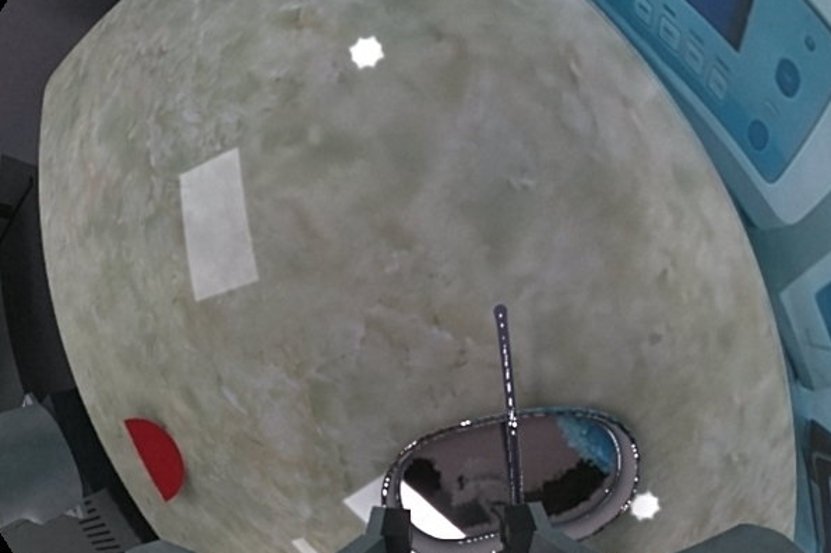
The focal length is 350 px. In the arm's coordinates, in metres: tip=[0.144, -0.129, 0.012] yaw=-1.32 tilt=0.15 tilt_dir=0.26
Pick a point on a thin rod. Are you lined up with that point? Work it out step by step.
Thin rod: pixel (510, 404)
Spot straight below the gripper: (448, 428)
Error right in the image ≈ 0.037 m
Error up in the image ≈ 0.018 m
Image right, in the arm's axes = (cos(yaw), sin(yaw)) = (cos(-1.32), sin(-1.32)) = (0.248, -0.969)
Image up, in the arm's axes = (-sin(yaw), cos(yaw)) = (0.969, 0.248)
Move = error right * image right + error up * image up = 0.037 * (0.248, -0.969) + 0.018 * (0.969, 0.248) = (0.027, -0.031) m
New position = tip + move = (0.144, -0.129) + (0.027, -0.031) = (0.171, -0.160) m
Length of the move = sqrt(0.027^2 + (-0.031)^2) = 0.041 m
Lined up (within 0.02 m)? 0.041 >= 0.02, so no
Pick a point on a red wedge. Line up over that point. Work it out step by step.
Red wedge: pixel (164, 472)
Spot straight below the gripper: (448, 428)
Error right in the image ≈ -0.251 m
Error up in the image ≈ -0.081 m
Image right, in the arm's axes = (cos(yaw), sin(yaw)) = (cos(-1.32), sin(-1.32)) = (0.248, -0.969)
Image up, in the arm's axes = (-sin(yaw), cos(yaw)) = (0.969, 0.248)
Move = error right * image right + error up * image up = -0.251 * (0.248, -0.969) + (-0.081) * (0.969, 0.248) = (-0.141, 0.223) m
New position = tip + move = (0.144, -0.129) + (-0.141, 0.223) = (0.003, 0.094) m
Length of the move = sqrt((-0.141)^2 + 0.223^2) = 0.264 m
Lined up already (within 0.02 m)? 0.264 >= 0.02, so no
